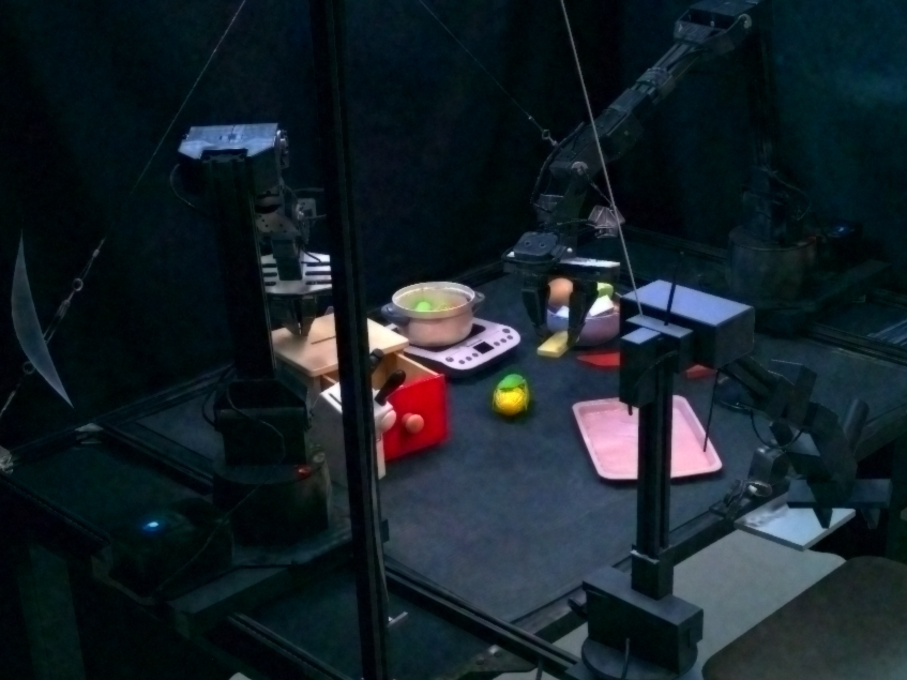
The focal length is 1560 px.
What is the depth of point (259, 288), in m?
1.576
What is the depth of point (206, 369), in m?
2.187
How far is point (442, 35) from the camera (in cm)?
232.3
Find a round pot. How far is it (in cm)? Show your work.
Position in the image: (433, 326)
Opposite edges: (381, 314), (473, 314)
Span in pixels = 473 - 381 = 92 px
Physical span ≈ 12.9 cm
Depth = focal length × physical span / span in pixels = 1560 × 12.9 / 92 = 218.7 cm
